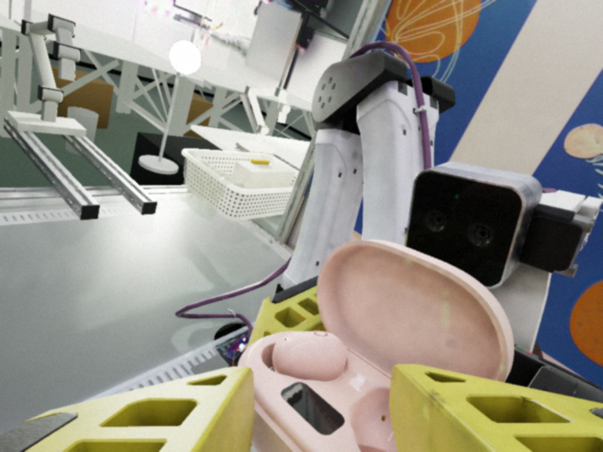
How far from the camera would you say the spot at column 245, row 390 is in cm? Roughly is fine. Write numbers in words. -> Seven centimetres
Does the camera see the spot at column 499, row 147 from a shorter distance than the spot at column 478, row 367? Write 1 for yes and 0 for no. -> 0
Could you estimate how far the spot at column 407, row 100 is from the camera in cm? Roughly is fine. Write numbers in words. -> Thirty-one centimetres
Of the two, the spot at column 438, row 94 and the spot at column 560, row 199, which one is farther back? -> The spot at column 438, row 94
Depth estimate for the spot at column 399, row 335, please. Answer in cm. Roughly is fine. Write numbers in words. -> Eleven centimetres
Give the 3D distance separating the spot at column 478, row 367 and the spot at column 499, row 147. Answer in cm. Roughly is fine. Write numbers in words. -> Fifty-eight centimetres
